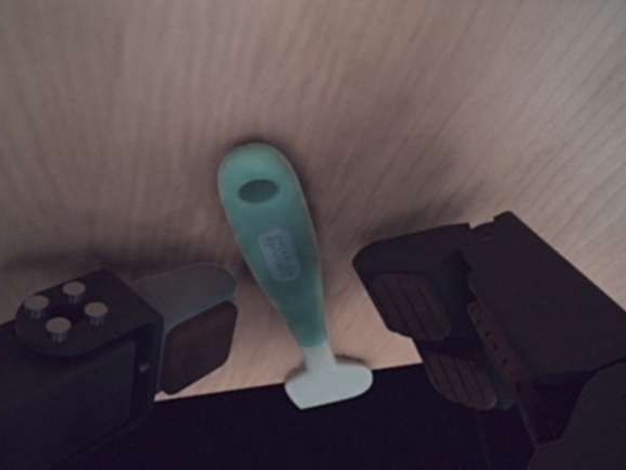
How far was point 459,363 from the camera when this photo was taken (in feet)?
0.416

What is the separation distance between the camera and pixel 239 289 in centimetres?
15.5

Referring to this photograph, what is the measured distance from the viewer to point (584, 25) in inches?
3.87

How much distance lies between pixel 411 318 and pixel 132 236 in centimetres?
6.4

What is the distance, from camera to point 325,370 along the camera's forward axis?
0.714ft

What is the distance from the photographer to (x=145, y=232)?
121mm

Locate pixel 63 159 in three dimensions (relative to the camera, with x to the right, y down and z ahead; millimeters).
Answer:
(-44, -13, 96)

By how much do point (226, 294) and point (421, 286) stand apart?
42 millimetres

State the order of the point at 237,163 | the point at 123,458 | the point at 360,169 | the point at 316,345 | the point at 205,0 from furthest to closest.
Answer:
the point at 123,458
the point at 316,345
the point at 360,169
the point at 237,163
the point at 205,0

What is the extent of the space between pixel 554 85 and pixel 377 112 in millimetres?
37

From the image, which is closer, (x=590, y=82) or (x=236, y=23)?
(x=236, y=23)

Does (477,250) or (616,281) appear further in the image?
(616,281)

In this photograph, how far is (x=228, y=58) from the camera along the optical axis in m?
0.086

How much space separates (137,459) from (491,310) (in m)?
1.054

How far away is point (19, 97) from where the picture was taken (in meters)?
0.083

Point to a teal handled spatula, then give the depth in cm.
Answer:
(260, 193), 10.9 cm

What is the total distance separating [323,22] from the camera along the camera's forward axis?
85 mm

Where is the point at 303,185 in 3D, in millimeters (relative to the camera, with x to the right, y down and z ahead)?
(-2, -11, 120)
